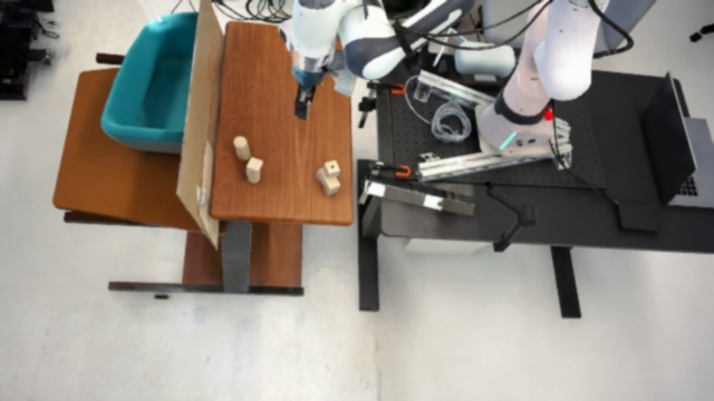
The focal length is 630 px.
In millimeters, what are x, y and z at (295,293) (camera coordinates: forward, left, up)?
(2166, 213, -320)

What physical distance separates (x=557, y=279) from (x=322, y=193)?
1235 millimetres

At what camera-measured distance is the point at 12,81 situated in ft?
7.63

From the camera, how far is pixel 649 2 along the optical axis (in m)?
2.15

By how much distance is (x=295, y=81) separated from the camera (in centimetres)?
170.1

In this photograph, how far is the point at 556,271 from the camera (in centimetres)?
242.0

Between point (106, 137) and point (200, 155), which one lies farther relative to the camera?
point (106, 137)

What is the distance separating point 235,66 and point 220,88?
80 mm

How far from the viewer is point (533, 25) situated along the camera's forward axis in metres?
1.44

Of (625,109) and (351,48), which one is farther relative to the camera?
(625,109)

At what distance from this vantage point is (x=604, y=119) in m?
1.90

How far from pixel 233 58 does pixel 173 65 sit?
0.23 meters

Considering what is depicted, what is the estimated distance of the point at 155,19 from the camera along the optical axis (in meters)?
1.71

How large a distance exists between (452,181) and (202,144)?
2.156ft

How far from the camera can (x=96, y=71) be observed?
1.76 m

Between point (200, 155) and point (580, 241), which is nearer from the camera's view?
point (200, 155)

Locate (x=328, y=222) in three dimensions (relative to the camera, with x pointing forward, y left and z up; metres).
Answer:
(1.542, 0.070, -0.053)
